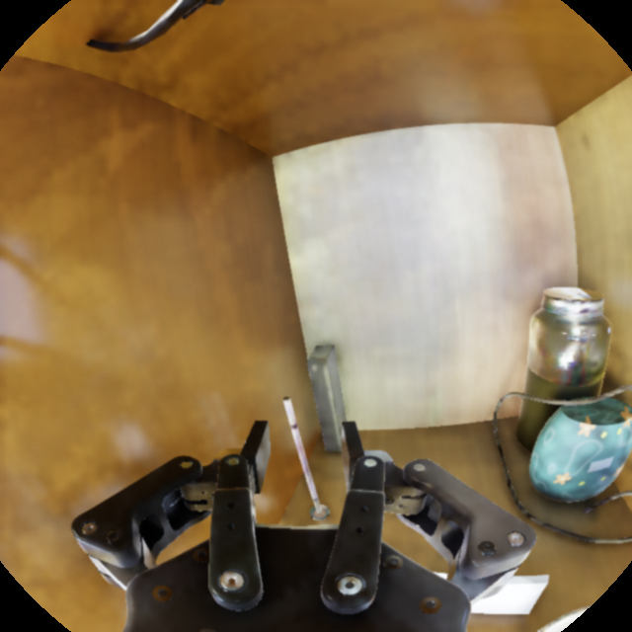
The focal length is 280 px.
line length the surface at (436, 185) to the cord at (572, 402): 0.234 metres.
straight-line distance the surface at (534, 209) to the surface at (462, 234): 0.094 metres.
camera range to the thin rod at (321, 511): 0.212 metres.
lens-to-grey box at (328, 407) distance: 0.287 metres.
